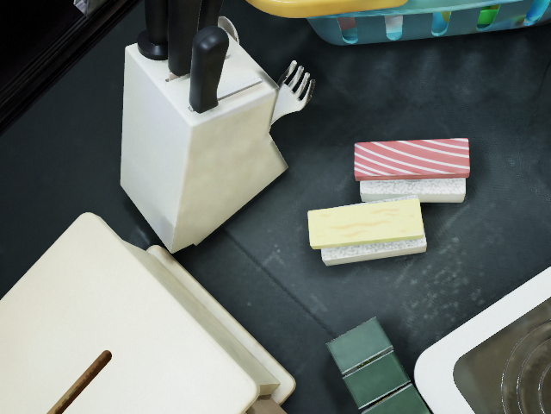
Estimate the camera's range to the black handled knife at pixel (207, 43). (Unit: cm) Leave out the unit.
28.0

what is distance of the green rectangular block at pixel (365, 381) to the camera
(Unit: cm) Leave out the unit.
35.6

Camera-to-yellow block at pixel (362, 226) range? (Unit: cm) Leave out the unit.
38.5

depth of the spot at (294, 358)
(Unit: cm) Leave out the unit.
40.5

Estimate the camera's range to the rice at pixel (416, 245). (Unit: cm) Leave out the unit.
38.7

